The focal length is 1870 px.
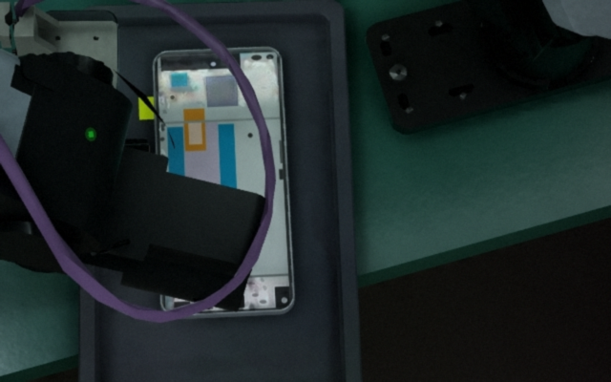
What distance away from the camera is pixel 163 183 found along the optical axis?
867 mm

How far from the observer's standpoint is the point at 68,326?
1.074 metres

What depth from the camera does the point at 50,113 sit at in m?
0.797

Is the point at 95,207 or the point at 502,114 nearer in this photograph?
the point at 95,207

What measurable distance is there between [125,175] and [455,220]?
0.290 metres

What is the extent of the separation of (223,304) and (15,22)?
19.7cm

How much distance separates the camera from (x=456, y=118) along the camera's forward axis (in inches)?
43.54

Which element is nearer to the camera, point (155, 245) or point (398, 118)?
point (155, 245)

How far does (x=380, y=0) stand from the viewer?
1.141m

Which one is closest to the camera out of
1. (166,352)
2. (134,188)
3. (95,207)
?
(95,207)

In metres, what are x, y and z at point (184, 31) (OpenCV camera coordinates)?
(-0.073, -0.096, 1.127)

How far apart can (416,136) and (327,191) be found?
0.065 meters

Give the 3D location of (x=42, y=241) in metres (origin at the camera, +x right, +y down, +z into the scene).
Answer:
(-0.113, 0.022, 0.808)

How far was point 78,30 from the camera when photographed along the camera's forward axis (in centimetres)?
98.3

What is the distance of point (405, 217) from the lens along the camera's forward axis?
1098 mm

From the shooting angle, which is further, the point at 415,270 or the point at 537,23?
the point at 415,270

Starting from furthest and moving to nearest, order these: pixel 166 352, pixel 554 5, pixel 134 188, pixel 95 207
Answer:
pixel 166 352 > pixel 554 5 > pixel 134 188 > pixel 95 207

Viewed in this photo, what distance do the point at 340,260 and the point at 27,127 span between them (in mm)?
325

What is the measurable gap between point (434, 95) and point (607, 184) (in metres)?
0.115

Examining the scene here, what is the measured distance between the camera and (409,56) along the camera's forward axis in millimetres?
1112

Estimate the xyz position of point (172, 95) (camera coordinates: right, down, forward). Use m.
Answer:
(-0.079, -0.056, 1.108)

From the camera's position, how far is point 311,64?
1122 millimetres
